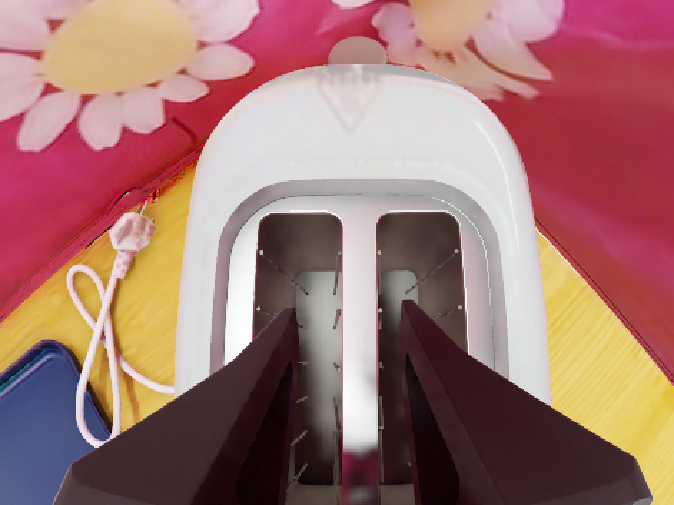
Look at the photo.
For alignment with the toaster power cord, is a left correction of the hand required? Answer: yes
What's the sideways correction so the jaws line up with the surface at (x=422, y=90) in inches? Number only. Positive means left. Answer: -1.1
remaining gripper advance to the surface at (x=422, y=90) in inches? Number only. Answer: 2.7
